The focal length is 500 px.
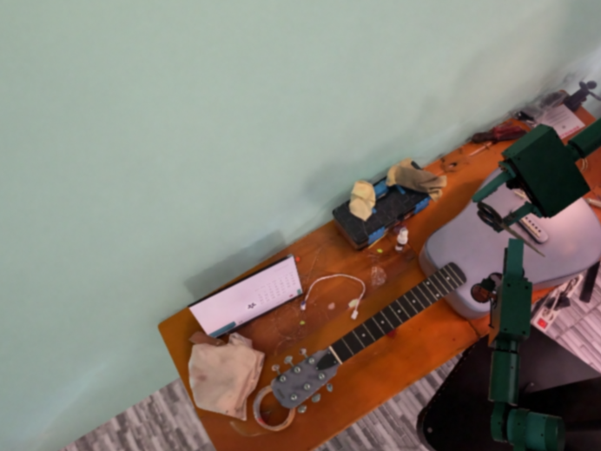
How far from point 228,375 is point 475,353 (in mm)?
749

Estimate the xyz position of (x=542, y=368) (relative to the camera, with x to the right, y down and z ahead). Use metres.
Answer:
(0.690, 0.407, 1.442)

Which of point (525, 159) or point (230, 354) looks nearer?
point (525, 159)

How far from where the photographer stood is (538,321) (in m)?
1.830

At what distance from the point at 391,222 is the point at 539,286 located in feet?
1.248

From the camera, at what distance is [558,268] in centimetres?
118.1

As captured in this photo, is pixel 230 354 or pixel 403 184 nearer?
pixel 230 354

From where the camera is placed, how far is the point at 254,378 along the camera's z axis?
118.7 cm

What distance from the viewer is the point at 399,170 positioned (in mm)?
1266

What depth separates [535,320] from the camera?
6.022 feet

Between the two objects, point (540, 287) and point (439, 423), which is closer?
point (540, 287)

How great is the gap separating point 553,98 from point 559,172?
65.2cm

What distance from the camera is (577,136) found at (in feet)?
2.995

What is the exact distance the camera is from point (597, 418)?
0.926 metres

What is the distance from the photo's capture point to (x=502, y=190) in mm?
1269

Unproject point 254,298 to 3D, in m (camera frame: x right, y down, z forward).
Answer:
(-0.110, 0.172, 1.179)

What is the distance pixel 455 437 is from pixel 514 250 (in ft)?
2.425
